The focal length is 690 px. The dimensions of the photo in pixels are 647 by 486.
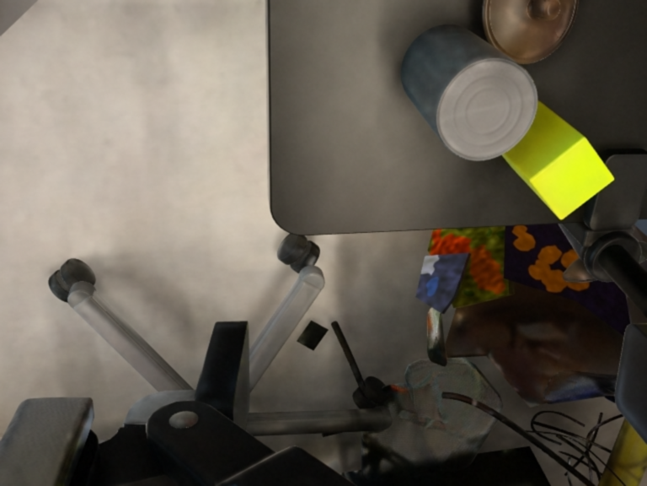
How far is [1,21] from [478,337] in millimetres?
725

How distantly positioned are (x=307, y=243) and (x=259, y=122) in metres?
0.219

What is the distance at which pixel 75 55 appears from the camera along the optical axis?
99.4cm

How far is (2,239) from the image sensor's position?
112.4cm

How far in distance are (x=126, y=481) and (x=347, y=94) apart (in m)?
0.257

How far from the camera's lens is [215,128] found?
108.0 cm

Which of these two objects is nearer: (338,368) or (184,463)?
(184,463)

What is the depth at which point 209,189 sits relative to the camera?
113.1 cm

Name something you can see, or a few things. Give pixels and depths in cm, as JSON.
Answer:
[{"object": "grey cylinder", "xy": [490, 92], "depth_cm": 27.7}, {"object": "yellow block", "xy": [541, 153], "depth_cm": 30.9}]

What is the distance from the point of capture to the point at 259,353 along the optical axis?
1.172 m

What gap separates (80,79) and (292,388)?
2.336 ft

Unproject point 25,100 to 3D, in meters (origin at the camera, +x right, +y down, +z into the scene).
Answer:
(-0.442, -0.211, 1.017)

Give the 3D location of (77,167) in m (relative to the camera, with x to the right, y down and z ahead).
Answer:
(-0.388, -0.119, 1.080)

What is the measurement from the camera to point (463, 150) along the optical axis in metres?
0.288

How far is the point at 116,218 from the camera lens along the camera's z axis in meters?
1.135

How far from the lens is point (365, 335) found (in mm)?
1335

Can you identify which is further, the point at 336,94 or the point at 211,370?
the point at 336,94

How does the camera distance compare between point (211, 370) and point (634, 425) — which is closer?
point (211, 370)
